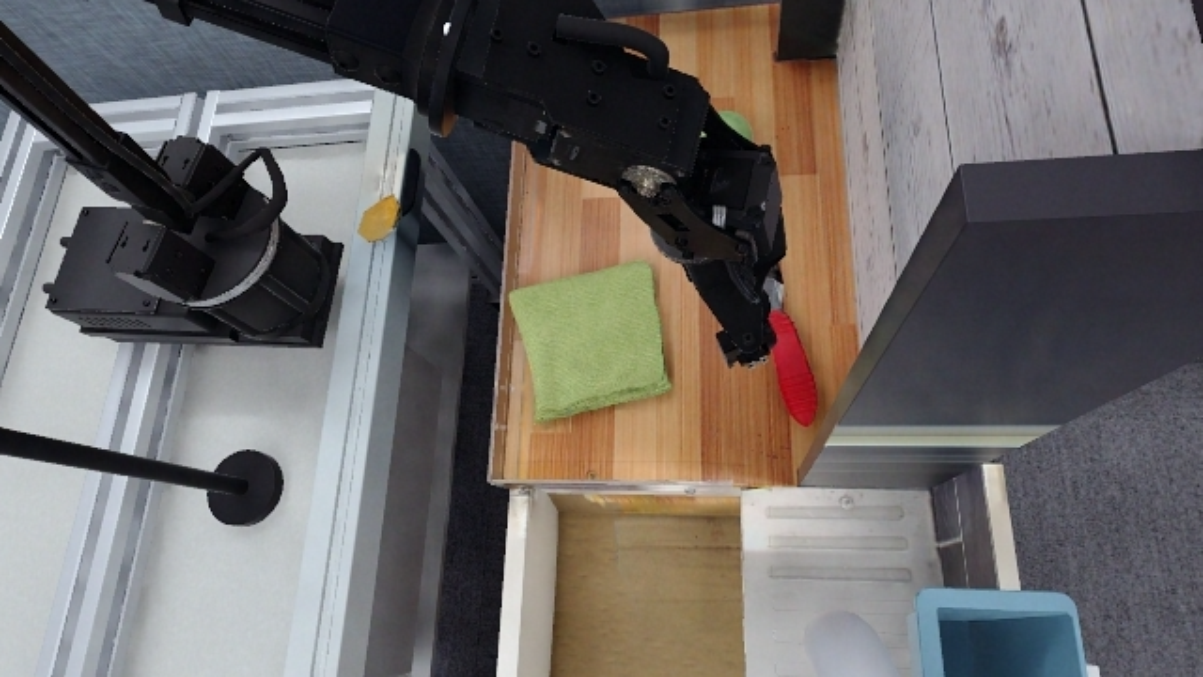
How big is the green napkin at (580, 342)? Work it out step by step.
Real span ~ 9.9 cm
Edges: (526, 354), (661, 325)
Span in pixels = sqrt((661 - 526)**2 + (354 - 325)**2) = 138 px
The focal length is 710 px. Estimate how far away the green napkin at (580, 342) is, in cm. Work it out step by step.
Depth = focal length * real span / span in pixels = 710 * 9.9 / 138 = 50.9 cm
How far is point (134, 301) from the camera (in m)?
0.52
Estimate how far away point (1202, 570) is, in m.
0.86
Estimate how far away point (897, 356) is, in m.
0.20
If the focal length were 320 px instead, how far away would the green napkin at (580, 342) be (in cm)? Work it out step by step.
Depth = focal length * real span / span in pixels = 320 * 9.9 / 138 = 23.0 cm
